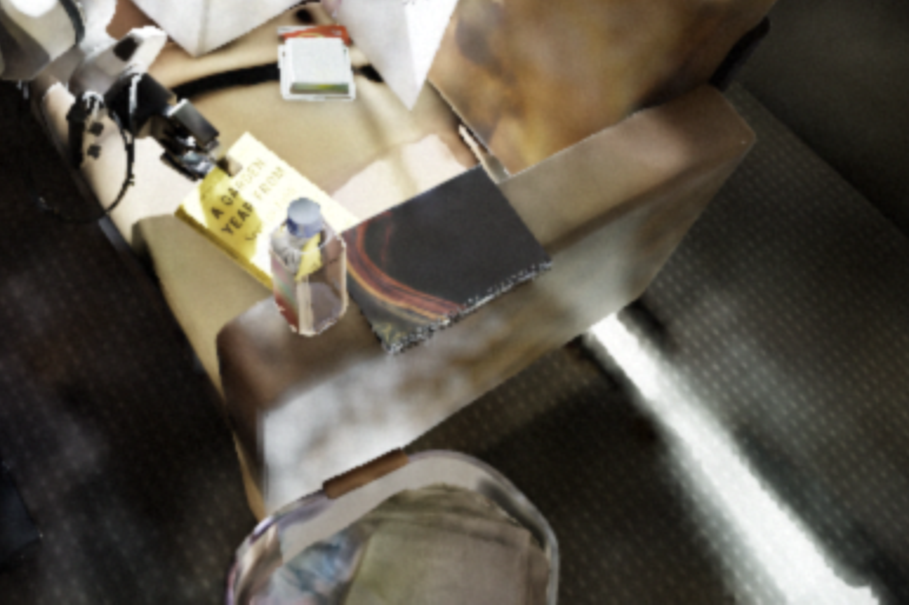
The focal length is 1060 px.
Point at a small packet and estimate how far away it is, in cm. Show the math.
Pixel: (316, 76)
Endpoints: (280, 65), (350, 61)
Span in the image = √((350 − 280)² + (65 − 61)²) = 70 px
Real span ≈ 10.3 cm
Distance from the camera = focal length × real span ÷ span in the image = 1060 × 10.3 ÷ 70 = 156.0 cm
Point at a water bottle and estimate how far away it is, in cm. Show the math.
Pixel: (309, 269)
Endpoints: (271, 278), (346, 273)
Span in the image = √((346 − 271)² + (278 − 273)²) = 75 px
Real span ≈ 7.3 cm
Distance from the camera = focal length × real span ÷ span in the image = 1060 × 7.3 ÷ 75 = 103.2 cm
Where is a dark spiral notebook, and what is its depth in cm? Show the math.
Pixel: (396, 255)
Endpoints: (355, 301), (515, 212)
Span in the image = √((515 − 355)² + (301 − 212)²) = 183 px
Real span ≈ 21.4 cm
Distance from the camera = focal length × real span ÷ span in the image = 1060 × 21.4 ÷ 183 = 124.0 cm
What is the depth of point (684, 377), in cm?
196.3
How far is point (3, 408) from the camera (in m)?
1.70
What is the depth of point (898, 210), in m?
2.29
